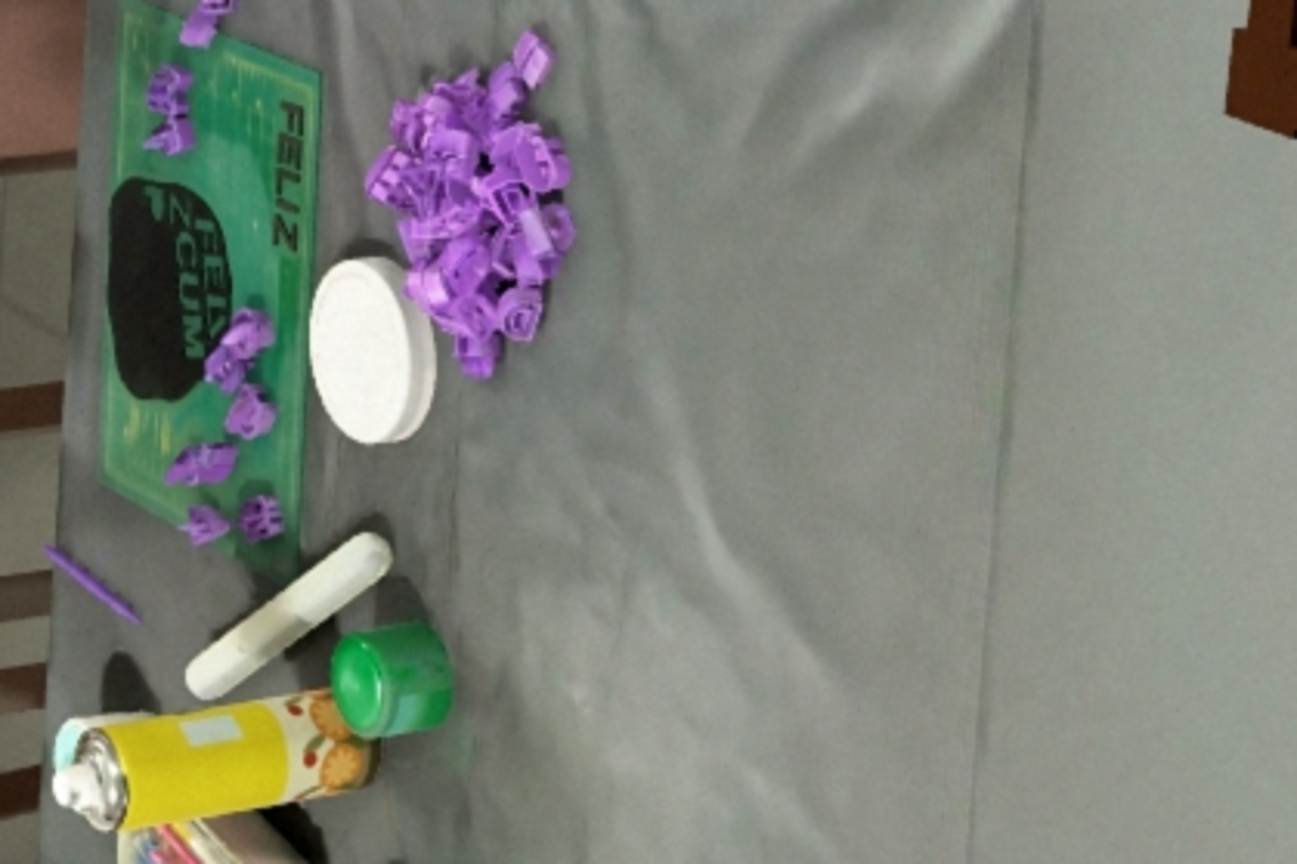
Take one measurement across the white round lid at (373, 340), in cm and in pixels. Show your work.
Real size ≈ 10.1 cm
Edges: (373, 257), (373, 442)
Apparent size = 442 - 257 = 185 px
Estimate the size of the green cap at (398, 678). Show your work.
Real size ≈ 6.9 cm
Edges: (331, 690), (451, 670)
Apparent size = sqrt((451 - 331)^2 + (690 - 670)^2) = 122 px
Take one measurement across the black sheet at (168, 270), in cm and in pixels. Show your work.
Real size ≈ 13.0 cm
Edges: (168, 183), (168, 401)
Apparent size = 401 - 183 = 218 px
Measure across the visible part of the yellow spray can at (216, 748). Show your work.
Real size ≈ 5.7 cm
Edges: (210, 709), (228, 813)
Apparent size = sqrt((228 - 210)^2 + (813 - 709)^2) = 106 px
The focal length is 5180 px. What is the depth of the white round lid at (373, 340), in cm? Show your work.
Depth = focal length * real size / apparent size = 5180 * 10.1 / 185 = 282.8 cm
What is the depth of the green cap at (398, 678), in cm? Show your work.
Depth = focal length * real size / apparent size = 5180 * 6.9 / 122 = 293.0 cm
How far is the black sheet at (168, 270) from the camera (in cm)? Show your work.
Depth = focal length * real size / apparent size = 5180 * 13.0 / 218 = 308.9 cm
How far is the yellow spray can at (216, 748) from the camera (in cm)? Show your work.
Depth = focal length * real size / apparent size = 5180 * 5.7 / 106 = 278.5 cm
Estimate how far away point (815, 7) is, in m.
2.480
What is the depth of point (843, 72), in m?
2.466
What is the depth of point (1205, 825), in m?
2.287
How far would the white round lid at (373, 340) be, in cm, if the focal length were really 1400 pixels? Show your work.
Depth = focal length * real size / apparent size = 1400 * 10.1 / 185 = 76.4 cm
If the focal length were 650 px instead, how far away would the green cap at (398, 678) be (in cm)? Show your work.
Depth = focal length * real size / apparent size = 650 * 6.9 / 122 = 36.8 cm
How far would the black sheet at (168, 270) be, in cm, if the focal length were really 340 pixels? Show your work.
Depth = focal length * real size / apparent size = 340 * 13.0 / 218 = 20.3 cm
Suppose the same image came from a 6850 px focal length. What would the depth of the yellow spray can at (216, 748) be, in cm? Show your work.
Depth = focal length * real size / apparent size = 6850 * 5.7 / 106 = 368.3 cm
